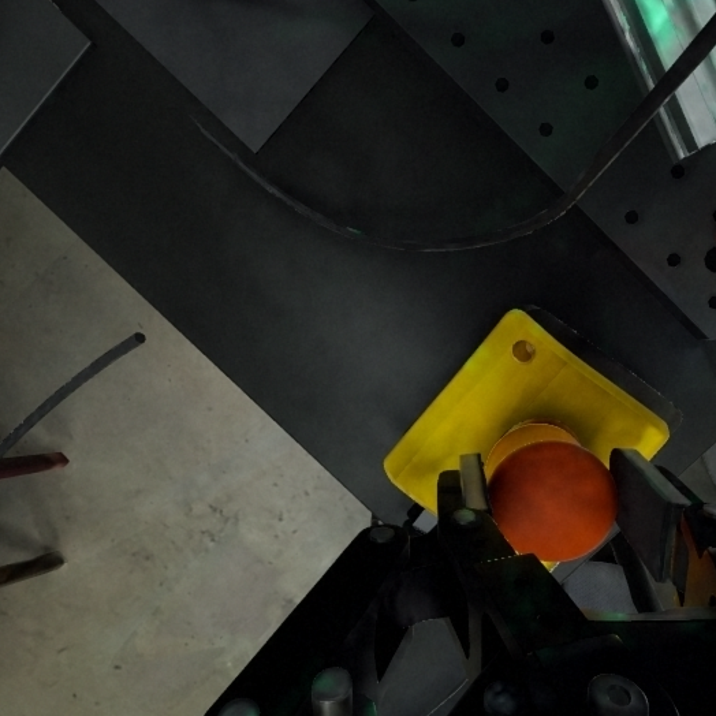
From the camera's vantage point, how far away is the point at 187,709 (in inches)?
46.40

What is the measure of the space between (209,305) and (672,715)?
0.23m

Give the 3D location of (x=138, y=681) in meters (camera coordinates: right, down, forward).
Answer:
(-0.472, 0.709, 1.190)

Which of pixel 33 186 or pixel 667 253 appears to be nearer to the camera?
pixel 667 253

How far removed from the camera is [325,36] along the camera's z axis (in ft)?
0.78

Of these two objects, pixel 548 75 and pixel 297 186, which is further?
pixel 297 186

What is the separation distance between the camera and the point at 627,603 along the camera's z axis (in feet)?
1.81

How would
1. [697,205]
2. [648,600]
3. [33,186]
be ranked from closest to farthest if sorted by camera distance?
[697,205] < [33,186] < [648,600]

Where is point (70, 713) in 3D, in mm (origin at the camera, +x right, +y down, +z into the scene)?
(-628, 790, 1219)

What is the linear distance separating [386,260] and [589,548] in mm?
148

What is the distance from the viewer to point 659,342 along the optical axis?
0.23 meters

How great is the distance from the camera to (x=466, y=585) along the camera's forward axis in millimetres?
96

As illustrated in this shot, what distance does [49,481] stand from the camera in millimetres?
1188

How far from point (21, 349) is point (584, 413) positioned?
49.43 inches

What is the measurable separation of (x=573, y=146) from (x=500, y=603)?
0.647ft

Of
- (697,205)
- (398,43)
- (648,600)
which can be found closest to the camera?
(697,205)

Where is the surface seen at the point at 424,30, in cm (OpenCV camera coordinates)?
(2.8, -13.3, 22.3)

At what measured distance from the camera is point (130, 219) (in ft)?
0.84

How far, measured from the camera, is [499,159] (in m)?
0.23

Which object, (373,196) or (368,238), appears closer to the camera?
(368,238)

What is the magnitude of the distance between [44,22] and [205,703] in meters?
1.30

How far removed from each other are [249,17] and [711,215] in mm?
212

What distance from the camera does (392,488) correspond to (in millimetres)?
248
